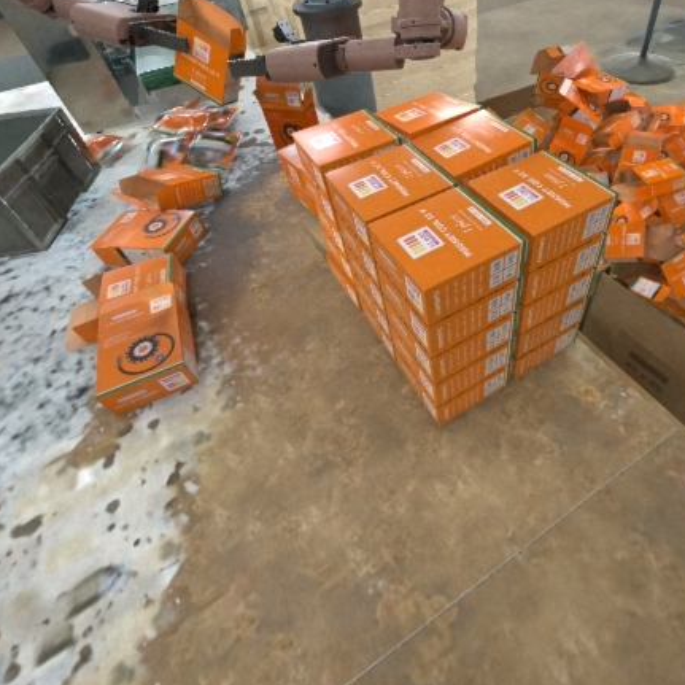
Measured from the camera, the open orange box at (170, 269) is 74.6 cm away.
The distance separating the plastic packet at (207, 147) and the stacked orange box at (433, 237) is roughly 81.1 cm.
Looking at the stacked orange box at (433, 237) and point (42, 135), the camera sits closer to the stacked orange box at (433, 237).
Seen from the camera, the plastic packet at (207, 147) lies at a depth of 99.8 cm.
Relative to the camera, point (169, 364) sits at a depth of 62.5 cm.
The depth of point (676, 369) minus the depth of point (286, 151) comes out to 24.7 cm.
